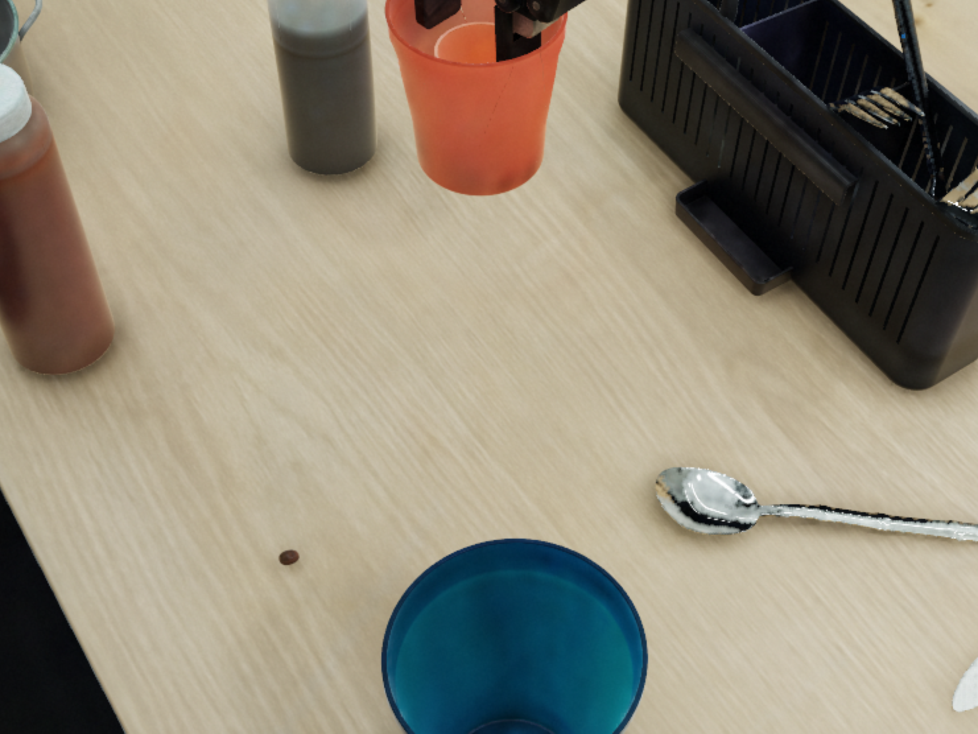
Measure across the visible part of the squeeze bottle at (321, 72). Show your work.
Real size ≈ 4.7 cm
Endpoints: (278, 76), (373, 68)
Size in the image = √((373 - 278)² + (76 - 68)²) = 95 px
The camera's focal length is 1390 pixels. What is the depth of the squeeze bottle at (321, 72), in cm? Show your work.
Distance = focal length × real size / size in the image = 1390 × 4.7 / 95 = 68.8 cm
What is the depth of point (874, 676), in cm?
58.2
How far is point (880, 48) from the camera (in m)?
0.671
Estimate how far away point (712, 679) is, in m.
0.577
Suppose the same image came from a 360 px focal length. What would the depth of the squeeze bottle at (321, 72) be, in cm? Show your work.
Distance = focal length × real size / size in the image = 360 × 4.7 / 95 = 17.8 cm
